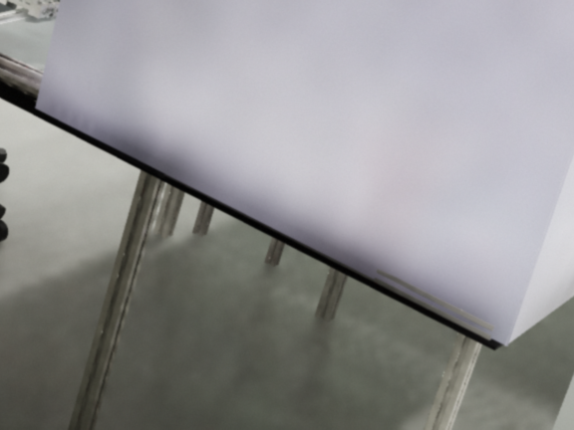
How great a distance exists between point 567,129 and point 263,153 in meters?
0.590

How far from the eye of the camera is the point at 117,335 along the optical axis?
409.5 cm

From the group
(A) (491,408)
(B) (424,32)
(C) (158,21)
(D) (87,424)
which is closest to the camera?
(B) (424,32)

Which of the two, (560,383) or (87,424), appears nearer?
(87,424)

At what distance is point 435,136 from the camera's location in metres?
3.597

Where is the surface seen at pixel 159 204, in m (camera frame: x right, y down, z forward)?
(-0.341, -0.028, 5.503)

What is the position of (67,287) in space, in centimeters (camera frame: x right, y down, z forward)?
(-52.4, 17.2, 489.1)

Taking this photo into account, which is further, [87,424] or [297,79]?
[87,424]

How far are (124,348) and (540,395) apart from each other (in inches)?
42.94

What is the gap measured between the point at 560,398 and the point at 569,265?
1.381 metres

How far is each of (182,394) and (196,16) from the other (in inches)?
43.85

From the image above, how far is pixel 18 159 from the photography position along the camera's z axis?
5506 mm

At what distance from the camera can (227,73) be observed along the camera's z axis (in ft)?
12.340

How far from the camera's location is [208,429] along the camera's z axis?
14.620ft

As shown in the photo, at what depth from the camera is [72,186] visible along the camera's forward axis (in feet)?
17.863

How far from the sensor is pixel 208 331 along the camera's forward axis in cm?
488.9

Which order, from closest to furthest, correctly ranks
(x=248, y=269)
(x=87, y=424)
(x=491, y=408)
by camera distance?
(x=87, y=424) < (x=491, y=408) < (x=248, y=269)

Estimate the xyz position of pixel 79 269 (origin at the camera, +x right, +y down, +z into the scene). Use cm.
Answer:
(-50.7, 13.2, 499.9)

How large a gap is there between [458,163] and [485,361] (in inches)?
65.80

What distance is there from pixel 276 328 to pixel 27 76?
49.25 inches

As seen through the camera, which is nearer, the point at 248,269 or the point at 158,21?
the point at 158,21

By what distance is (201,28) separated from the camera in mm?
3762

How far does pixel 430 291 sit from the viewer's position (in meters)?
3.668
